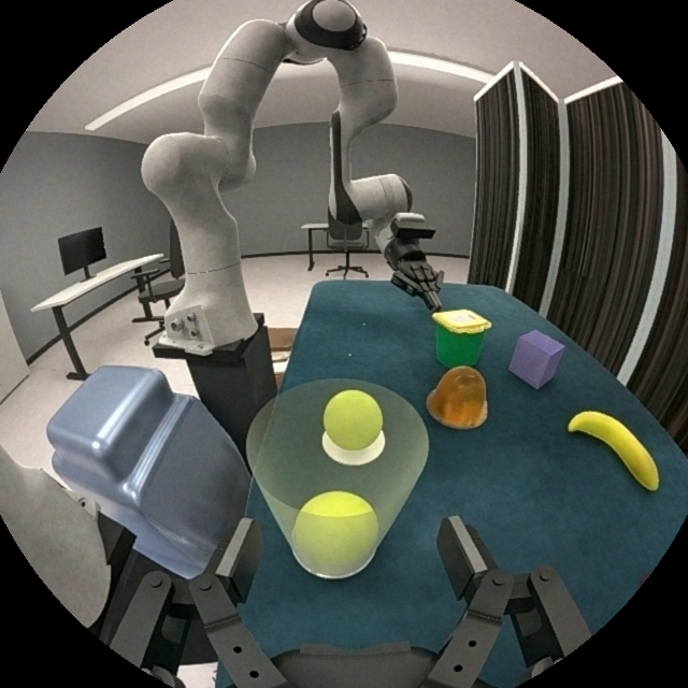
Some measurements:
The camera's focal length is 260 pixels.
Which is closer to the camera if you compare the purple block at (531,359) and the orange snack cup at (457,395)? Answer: The orange snack cup
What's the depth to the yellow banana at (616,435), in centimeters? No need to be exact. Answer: 21 cm
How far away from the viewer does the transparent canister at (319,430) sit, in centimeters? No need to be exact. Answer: 15 cm
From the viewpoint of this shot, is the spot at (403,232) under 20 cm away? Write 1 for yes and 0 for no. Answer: 0
